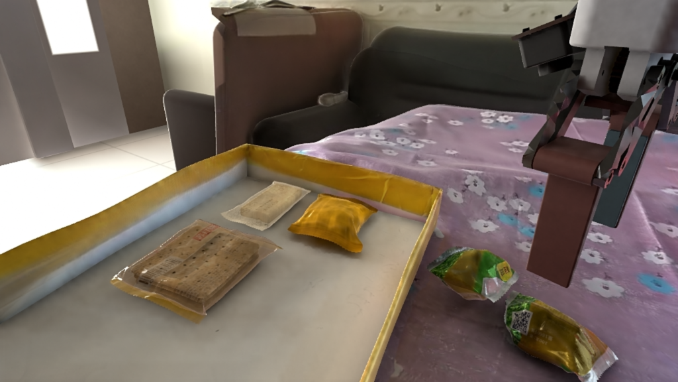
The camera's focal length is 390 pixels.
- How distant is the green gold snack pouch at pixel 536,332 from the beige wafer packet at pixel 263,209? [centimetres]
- 23.7 centimetres.
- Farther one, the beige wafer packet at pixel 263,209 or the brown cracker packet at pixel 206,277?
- The beige wafer packet.
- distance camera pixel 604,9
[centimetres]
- 14.9 centimetres.
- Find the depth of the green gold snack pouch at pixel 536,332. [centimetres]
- 24.2 centimetres.
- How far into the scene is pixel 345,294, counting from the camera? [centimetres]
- 28.2 centimetres.
